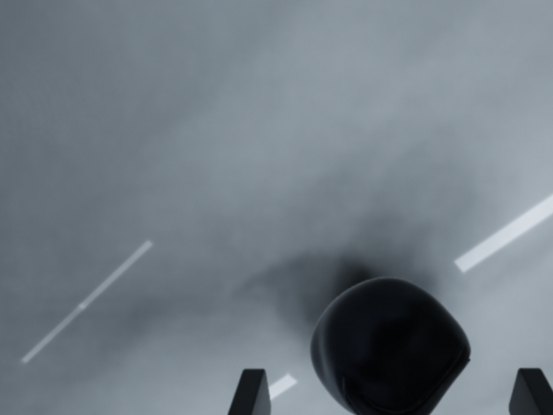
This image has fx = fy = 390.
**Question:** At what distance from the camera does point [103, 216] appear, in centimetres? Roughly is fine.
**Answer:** 17 cm.

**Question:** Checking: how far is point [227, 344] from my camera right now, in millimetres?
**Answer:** 188 mm.

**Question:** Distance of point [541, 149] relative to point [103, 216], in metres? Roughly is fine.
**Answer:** 0.17 m.

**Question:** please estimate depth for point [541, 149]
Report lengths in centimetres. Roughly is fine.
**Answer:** 13 cm.

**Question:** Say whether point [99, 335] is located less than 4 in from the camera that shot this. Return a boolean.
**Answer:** False

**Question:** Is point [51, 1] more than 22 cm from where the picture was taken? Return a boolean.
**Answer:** False

